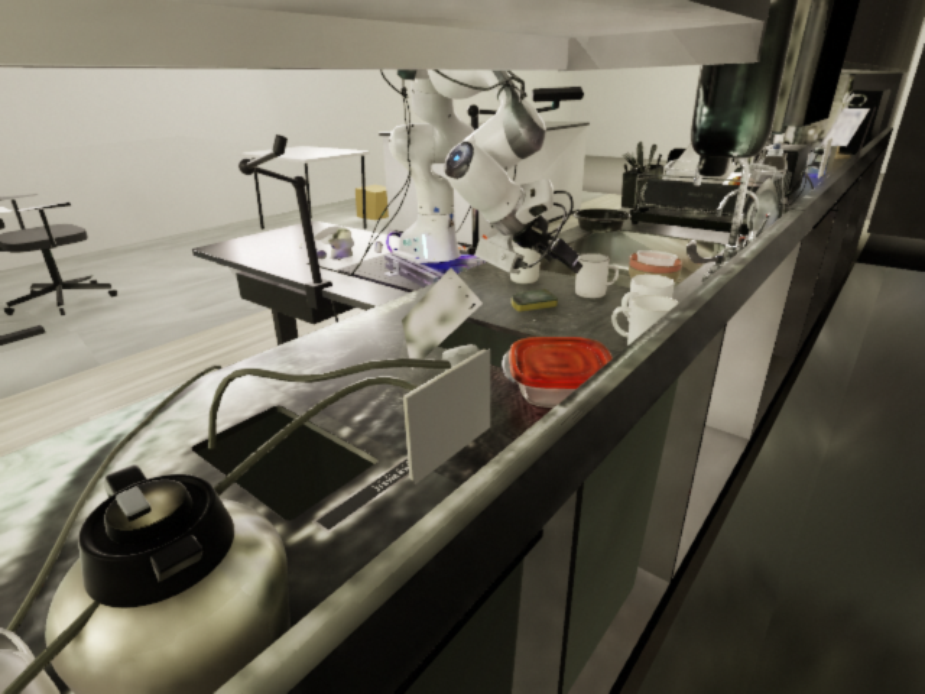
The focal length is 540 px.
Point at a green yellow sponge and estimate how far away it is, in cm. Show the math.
Location: (544, 295)
Opposite edges: (511, 302), (556, 296)
Span in the image = sqrt((556 - 511)^2 + (302 - 296)^2) = 45 px
Actual span: about 10.0 cm
Depth = focal length * actual span / span in the image = 540 * 10.0 / 45 = 120.0 cm
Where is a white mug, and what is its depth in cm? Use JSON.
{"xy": [596, 288], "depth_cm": 120.0}
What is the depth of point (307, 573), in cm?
53.9
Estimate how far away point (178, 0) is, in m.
0.45
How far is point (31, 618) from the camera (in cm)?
49.9
